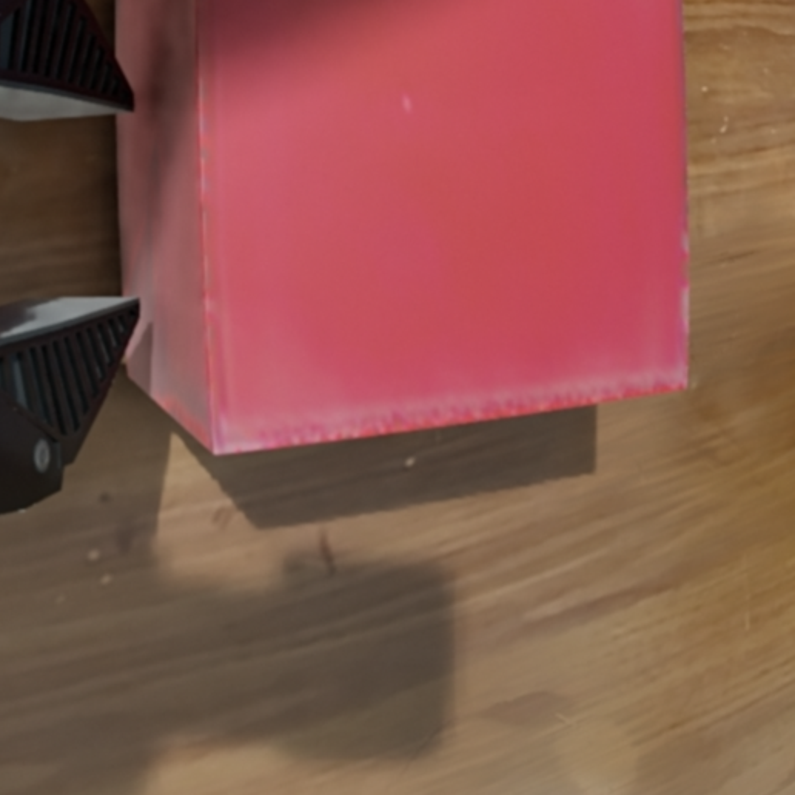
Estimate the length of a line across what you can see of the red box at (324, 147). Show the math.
True size: about 13.0 cm
Edges: (117, 150), (687, 143)
Size in pixels = sqrt((687 - 117)^2 + (150 - 143)^2) = 570 px
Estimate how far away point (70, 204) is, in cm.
24.1
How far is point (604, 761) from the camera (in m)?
0.336
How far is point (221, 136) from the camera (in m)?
0.170
